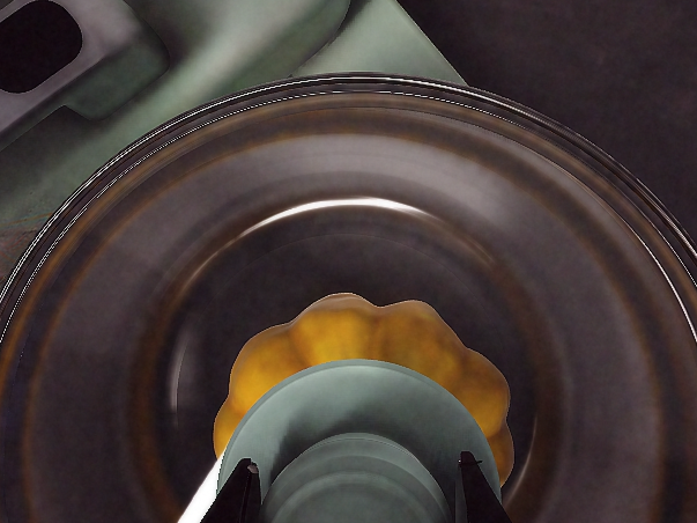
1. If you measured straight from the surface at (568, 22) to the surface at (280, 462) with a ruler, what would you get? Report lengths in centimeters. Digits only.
23.6
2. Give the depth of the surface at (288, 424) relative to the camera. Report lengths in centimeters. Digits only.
13.7
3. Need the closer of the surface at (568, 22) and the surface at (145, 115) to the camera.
surface at (145, 115)
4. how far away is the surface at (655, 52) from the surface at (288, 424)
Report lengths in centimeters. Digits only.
24.2
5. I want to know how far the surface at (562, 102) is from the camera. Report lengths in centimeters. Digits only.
30.9
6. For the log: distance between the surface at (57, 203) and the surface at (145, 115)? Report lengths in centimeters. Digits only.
3.3
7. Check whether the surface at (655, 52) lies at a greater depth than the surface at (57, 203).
Yep.
